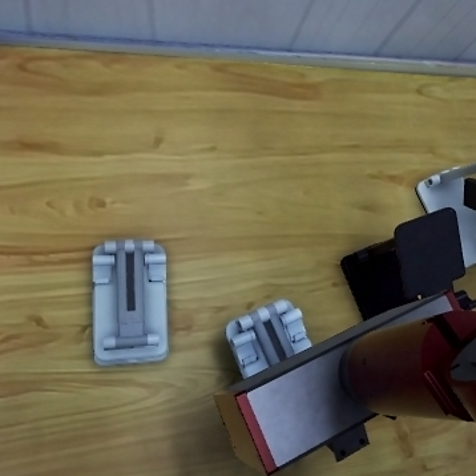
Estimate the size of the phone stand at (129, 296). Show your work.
Physical size ~ 11.2 cm
Edges: (129, 239), (131, 364)
Apparent size = sqrt((131 - 129)**2 + (364 - 239)**2) = 125 px
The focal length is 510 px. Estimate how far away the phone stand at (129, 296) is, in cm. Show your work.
Depth = focal length * physical size / apparent size = 510 * 11.2 / 125 = 45.7 cm
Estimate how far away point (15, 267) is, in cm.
46.2
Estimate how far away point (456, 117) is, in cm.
64.6
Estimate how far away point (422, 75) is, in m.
0.650
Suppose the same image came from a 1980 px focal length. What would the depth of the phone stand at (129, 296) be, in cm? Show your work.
Depth = focal length * physical size / apparent size = 1980 * 11.2 / 125 = 177.4 cm
